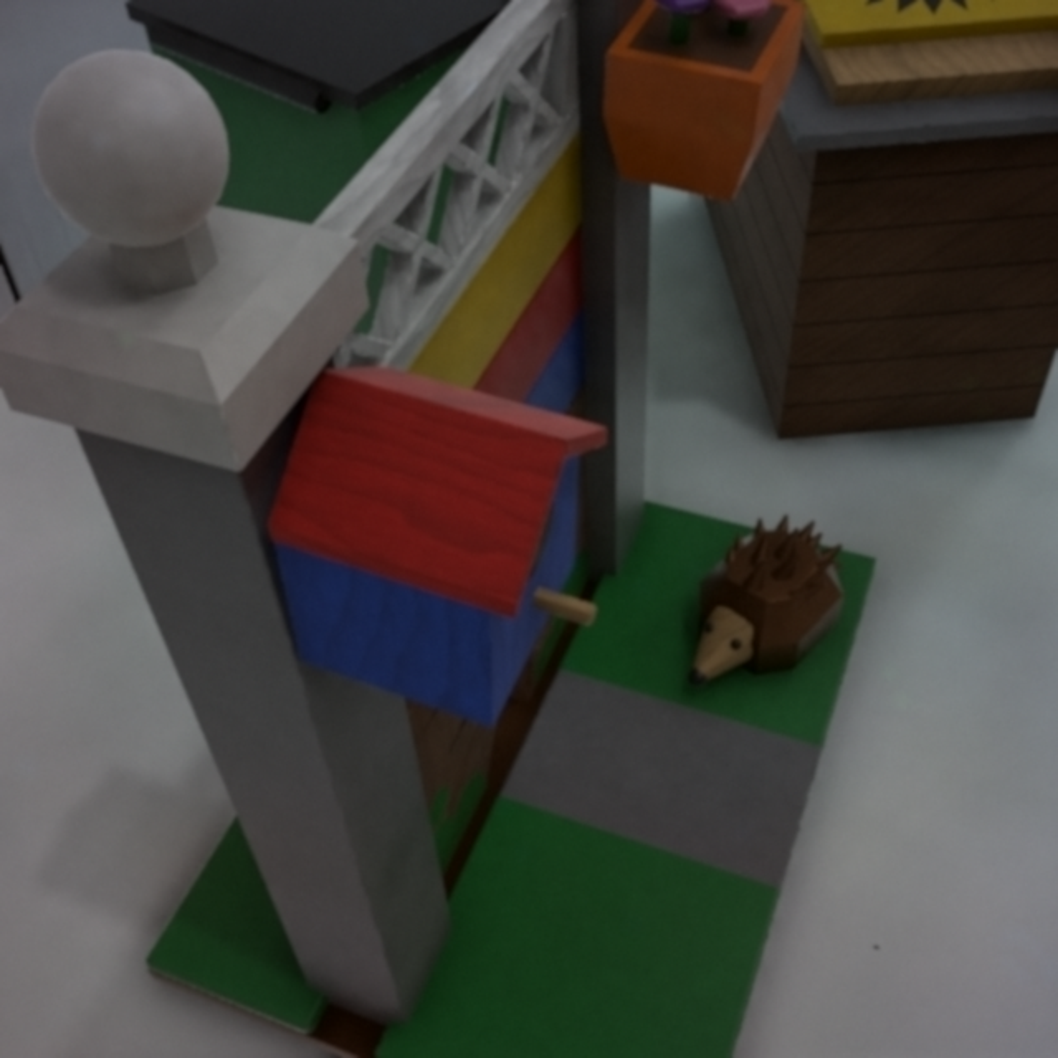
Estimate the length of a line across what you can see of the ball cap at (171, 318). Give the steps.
Physical size ≈ 4.0 cm
Opposite edges: (138, 444), (223, 127)
Size in pixels = sqrt((223 - 138)^2 + (444 - 127)^2) = 328 px
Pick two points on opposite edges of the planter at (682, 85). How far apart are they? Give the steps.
Physical size ≈ 3.8 cm
Opposite edges: (605, 70), (780, 105)
Size in pixels = sqrt((780 - 605)^2 + (105 - 70)^2) = 178 px
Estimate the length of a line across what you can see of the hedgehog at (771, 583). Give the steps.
Physical size ≈ 4.7 cm
Opposite edges: (760, 675), (780, 519)
Size in pixels = sqrt((780 - 760)^2 + (675 - 519)^2) = 157 px
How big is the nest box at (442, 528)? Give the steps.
Physical size ≈ 4.6 cm
Opposite edges: (397, 694), (480, 392)
Size in pixels = sqrt((480 - 397)^2 + (694 - 392)^2) = 313 px
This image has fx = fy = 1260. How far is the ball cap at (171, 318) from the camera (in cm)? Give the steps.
Depth = focal length * physical size / size in pixels = 1260 * 4.0 / 328 = 15.4 cm
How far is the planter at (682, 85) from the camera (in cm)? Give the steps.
Depth = focal length * physical size / size in pixels = 1260 * 3.8 / 178 = 26.9 cm
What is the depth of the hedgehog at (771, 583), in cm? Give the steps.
Depth = focal length * physical size / size in pixels = 1260 * 4.7 / 157 = 37.7 cm
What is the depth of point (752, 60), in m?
0.250
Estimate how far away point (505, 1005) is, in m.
0.296
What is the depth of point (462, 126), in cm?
22.3
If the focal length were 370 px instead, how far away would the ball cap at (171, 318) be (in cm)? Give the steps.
Depth = focal length * physical size / size in pixels = 370 * 4.0 / 328 = 4.5 cm
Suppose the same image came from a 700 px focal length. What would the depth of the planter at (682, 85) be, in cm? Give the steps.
Depth = focal length * physical size / size in pixels = 700 * 3.8 / 178 = 14.9 cm
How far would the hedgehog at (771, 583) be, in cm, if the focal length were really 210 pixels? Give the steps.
Depth = focal length * physical size / size in pixels = 210 * 4.7 / 157 = 6.3 cm
